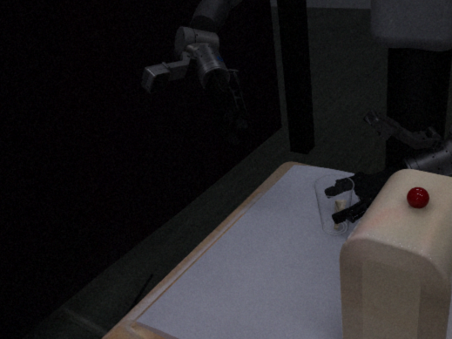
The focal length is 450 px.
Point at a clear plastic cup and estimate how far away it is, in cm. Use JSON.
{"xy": [333, 201], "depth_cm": 76.7}
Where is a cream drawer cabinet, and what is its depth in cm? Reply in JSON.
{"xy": [380, 261], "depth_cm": 48.7}
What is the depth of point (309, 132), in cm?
243.7
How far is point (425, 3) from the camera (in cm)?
83.0
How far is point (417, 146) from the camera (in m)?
0.746
